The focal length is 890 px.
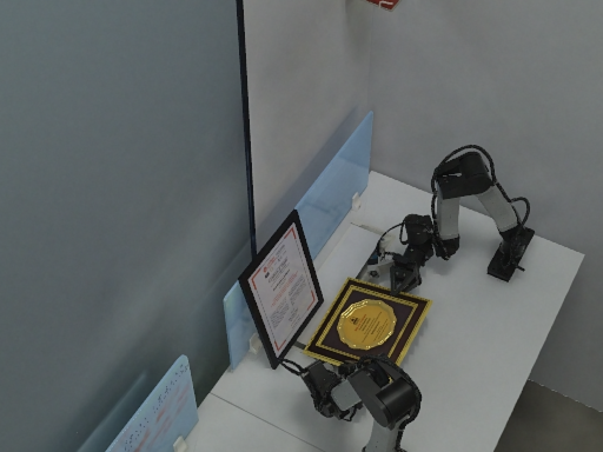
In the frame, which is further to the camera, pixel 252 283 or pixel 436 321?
pixel 436 321

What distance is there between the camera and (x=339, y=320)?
2309 mm

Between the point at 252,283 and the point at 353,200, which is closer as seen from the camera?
the point at 252,283

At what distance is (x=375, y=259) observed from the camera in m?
2.407

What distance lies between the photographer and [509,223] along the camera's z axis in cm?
234.3

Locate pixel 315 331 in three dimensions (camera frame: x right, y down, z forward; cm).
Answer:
(3.6, 27.7, 233.6)

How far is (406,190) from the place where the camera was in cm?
267.7

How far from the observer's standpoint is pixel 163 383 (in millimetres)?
1885

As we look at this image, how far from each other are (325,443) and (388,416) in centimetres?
45.8

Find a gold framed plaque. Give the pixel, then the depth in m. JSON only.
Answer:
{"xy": [382, 317], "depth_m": 2.287}

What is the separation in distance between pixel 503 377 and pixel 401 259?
0.396 m

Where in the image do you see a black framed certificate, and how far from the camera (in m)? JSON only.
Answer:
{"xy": [273, 281], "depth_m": 2.169}

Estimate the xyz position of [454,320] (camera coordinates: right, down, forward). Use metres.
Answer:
(0.406, 0.252, 2.362)

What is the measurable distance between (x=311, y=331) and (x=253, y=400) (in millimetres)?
250

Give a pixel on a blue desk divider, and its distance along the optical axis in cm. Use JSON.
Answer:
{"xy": [317, 200], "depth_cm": 232.4}

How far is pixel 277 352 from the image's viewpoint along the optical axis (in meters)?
2.253

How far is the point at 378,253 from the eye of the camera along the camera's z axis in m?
2.430

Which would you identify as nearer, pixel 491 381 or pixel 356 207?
pixel 491 381

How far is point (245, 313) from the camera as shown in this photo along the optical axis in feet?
7.119

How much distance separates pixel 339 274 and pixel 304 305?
18.6 cm
